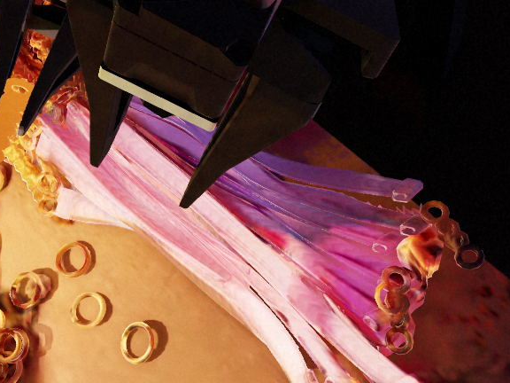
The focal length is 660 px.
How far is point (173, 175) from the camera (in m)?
0.47
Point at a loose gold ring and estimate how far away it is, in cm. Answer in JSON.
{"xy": [138, 324], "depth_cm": 48.0}
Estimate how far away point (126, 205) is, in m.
0.48
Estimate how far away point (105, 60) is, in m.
0.12
